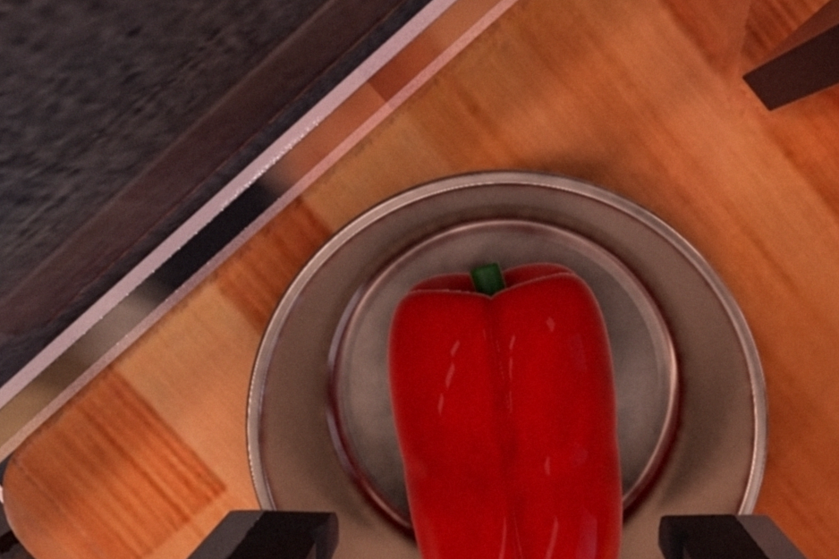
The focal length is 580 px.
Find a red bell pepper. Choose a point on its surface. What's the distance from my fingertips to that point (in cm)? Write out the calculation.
Where the fingertips would meet: at (498, 552), depth: about 8.7 cm
Red bell pepper: at (498, 445), depth: about 10.0 cm
Forward = object depth - fingertip depth = 10.0 - 8.7 = 1.3 cm
Right of the fingertips: about 0.0 cm
Down from the fingertips: about -1.2 cm
Distance = sqrt(forward^2 + right^2 + down^2) = sqrt(1.3^2 + 0.0^2 + (-1.2)^2) = 1.8 cm
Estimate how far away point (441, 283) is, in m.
0.123
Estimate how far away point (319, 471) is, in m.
0.133
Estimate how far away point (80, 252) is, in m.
0.145
